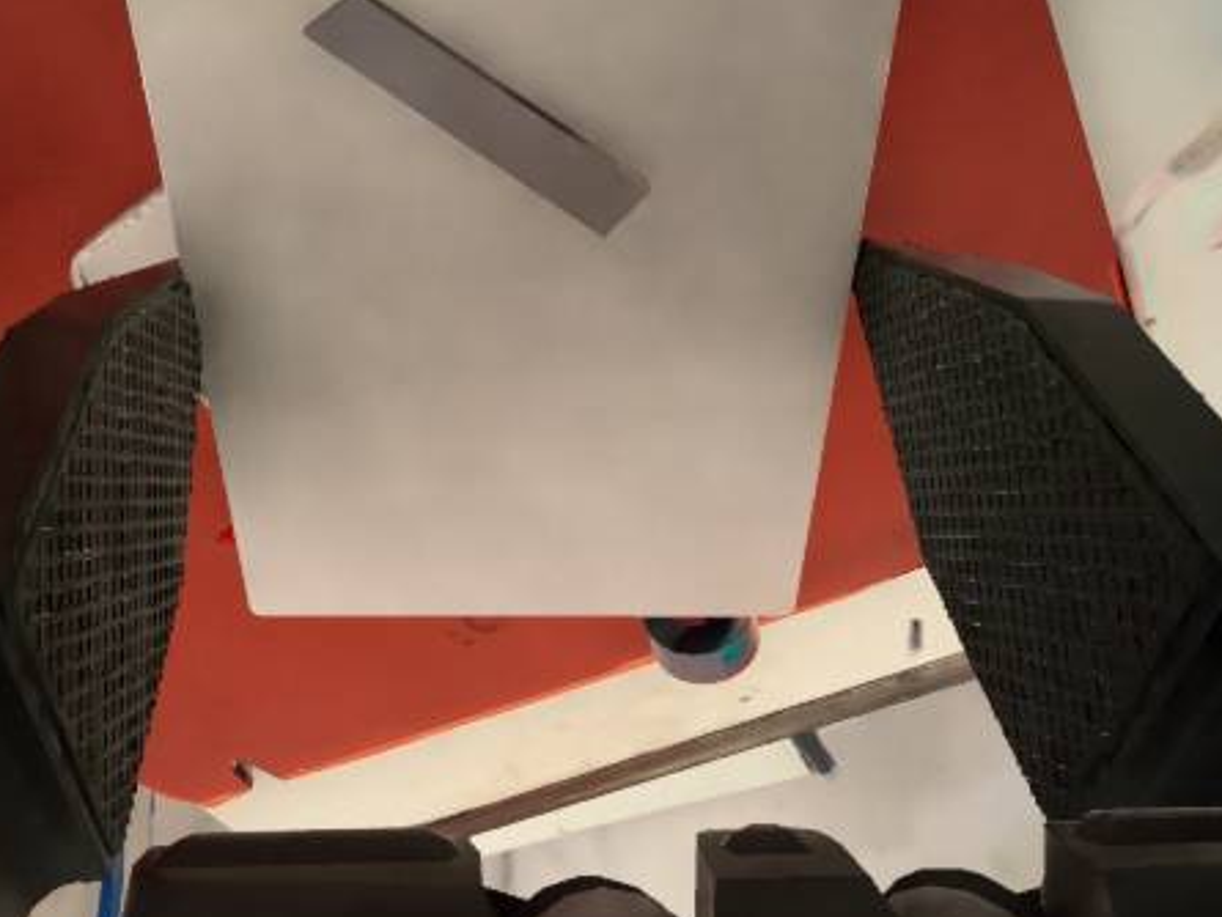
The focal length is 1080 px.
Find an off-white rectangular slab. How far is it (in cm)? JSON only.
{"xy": [435, 402], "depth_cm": 10.8}
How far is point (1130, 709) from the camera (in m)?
0.065
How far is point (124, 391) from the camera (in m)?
0.079
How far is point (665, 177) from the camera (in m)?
0.093
